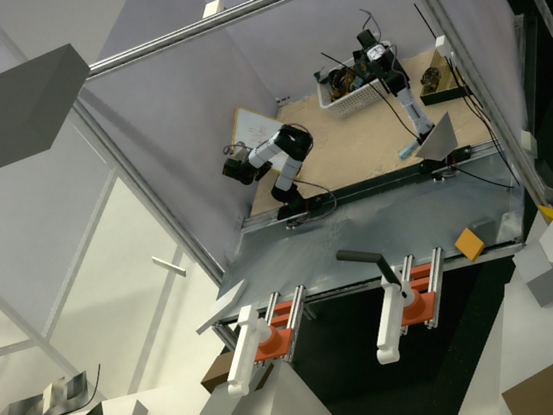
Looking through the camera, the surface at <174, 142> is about 14 ft away.
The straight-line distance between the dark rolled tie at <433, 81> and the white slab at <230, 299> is 4 ft.
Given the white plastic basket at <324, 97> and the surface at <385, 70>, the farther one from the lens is the white plastic basket at <324, 97>.
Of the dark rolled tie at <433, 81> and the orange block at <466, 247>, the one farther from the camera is the dark rolled tie.
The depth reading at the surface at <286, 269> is 13 ft.
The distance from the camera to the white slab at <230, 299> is 13 ft.
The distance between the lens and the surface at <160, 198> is 13 ft.
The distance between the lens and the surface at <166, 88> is 14 ft.
